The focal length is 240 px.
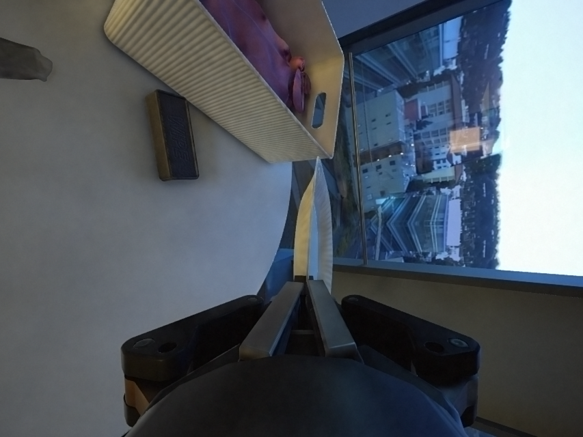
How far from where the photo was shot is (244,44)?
42.8 cm

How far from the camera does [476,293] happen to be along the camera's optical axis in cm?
135.3

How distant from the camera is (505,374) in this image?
1.342 metres

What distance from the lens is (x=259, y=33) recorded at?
444 mm

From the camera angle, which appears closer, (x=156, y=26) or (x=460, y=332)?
(x=156, y=26)

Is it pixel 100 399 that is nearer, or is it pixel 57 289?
pixel 57 289

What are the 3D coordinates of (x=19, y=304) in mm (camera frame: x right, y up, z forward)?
(-274, -87, 257)

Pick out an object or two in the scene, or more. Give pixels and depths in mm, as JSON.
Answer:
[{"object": "dark grey eraser block", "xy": [179, 137], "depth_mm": 368}, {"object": "white plate", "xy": [310, 263], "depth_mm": 264}]

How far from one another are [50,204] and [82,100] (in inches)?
5.09

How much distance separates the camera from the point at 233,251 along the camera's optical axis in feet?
1.598

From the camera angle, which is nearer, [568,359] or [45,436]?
[45,436]

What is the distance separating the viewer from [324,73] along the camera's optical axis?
23.39 inches

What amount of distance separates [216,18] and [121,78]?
17.7cm

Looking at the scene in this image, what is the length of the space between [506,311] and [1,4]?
199.2cm

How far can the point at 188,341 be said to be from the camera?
0.286 ft

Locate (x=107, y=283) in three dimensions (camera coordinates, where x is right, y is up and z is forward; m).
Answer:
(-0.233, -0.083, 0.317)

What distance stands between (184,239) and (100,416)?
0.784 ft

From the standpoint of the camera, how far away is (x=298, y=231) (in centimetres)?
19.7
